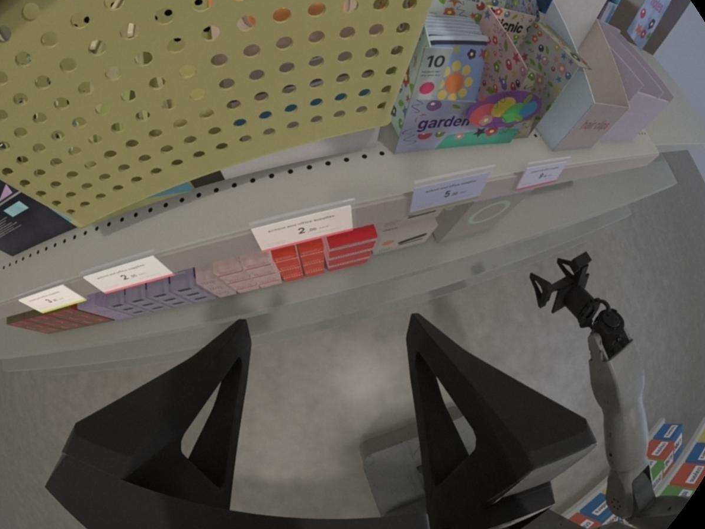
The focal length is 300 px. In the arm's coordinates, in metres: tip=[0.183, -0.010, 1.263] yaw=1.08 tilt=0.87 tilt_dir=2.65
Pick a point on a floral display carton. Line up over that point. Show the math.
Floral display carton: at (423, 78)
Where the gripper would land: (327, 352)
Error right in the picture ≈ 0.065 m
Error up in the picture ≈ 0.166 m
Picture right, in the arm's axes = (cos(yaw), sin(yaw)) = (cos(1.08), sin(1.08)) = (0.471, 0.882)
Picture up, in the arm's axes = (-sin(yaw), cos(yaw)) = (-0.882, 0.471)
Move = error right * picture right + error up * picture up = 0.065 * (0.471, 0.882) + 0.166 * (-0.882, 0.471) = (-0.116, 0.136) m
New position = tip + move = (0.183, -0.010) + (-0.116, 0.136) = (0.067, 0.126) m
Distance to move = sqrt((-0.116)^2 + 0.136^2) = 0.179 m
Already lined up (within 0.02 m)? 0.179 >= 0.02, so no
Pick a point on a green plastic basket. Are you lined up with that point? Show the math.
Green plastic basket: at (204, 129)
Where the gripper would land: (327, 352)
Error right in the picture ≈ -0.073 m
Error up in the picture ≈ 0.106 m
Picture right, in the arm's axes = (cos(yaw), sin(yaw)) = (cos(1.08), sin(1.08)) = (0.471, 0.882)
Picture up, in the arm's axes = (-sin(yaw), cos(yaw)) = (-0.882, 0.471)
Move = error right * picture right + error up * picture up = -0.073 * (0.471, 0.882) + 0.106 * (-0.882, 0.471) = (-0.128, -0.014) m
New position = tip + move = (0.183, -0.010) + (-0.128, -0.014) = (0.055, -0.024) m
Distance to move = sqrt((-0.128)^2 + (-0.014)^2) = 0.129 m
Lined up (within 0.02 m)? 0.129 >= 0.02, so no
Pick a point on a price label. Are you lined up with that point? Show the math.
Price label: at (454, 191)
Where the gripper would land: (327, 352)
Error right in the picture ≈ 0.115 m
Error up in the picture ≈ 0.129 m
Picture right, in the arm's axes = (cos(yaw), sin(yaw)) = (cos(1.08), sin(1.08)) = (0.471, 0.882)
Picture up, in the arm's axes = (-sin(yaw), cos(yaw)) = (-0.882, 0.471)
Move = error right * picture right + error up * picture up = 0.115 * (0.471, 0.882) + 0.129 * (-0.882, 0.471) = (-0.060, 0.162) m
New position = tip + move = (0.183, -0.010) + (-0.060, 0.162) = (0.123, 0.152) m
Distance to move = sqrt((-0.060)^2 + 0.162^2) = 0.173 m
Lined up (within 0.02 m)? 0.173 >= 0.02, so no
